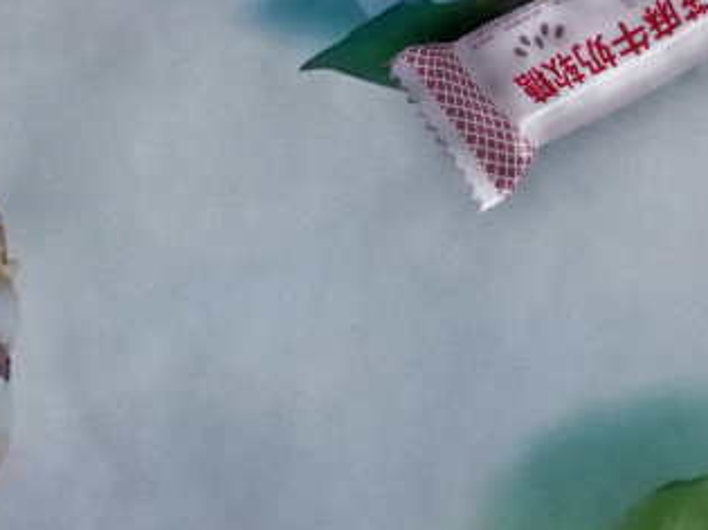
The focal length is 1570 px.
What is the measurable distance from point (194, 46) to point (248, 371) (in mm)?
72

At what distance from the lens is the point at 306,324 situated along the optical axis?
0.292 metres

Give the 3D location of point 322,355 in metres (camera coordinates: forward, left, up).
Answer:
(0.288, 0.006, -0.017)

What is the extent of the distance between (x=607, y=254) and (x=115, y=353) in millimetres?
96

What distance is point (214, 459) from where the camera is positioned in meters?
0.288

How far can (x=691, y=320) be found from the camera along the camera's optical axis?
26.9 cm

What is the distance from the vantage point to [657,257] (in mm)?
275

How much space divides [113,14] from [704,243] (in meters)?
0.135

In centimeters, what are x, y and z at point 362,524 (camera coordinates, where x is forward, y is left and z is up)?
(27.4, -0.2, -4.5)

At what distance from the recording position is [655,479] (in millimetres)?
261

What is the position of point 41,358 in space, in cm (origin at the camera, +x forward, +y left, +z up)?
(30.7, 6.1, -1.8)

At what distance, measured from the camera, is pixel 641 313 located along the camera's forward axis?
10.71 inches

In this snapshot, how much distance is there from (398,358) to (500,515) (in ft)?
0.113

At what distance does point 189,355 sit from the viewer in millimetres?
297

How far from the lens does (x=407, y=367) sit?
282 mm

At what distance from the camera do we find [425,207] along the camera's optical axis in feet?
0.959
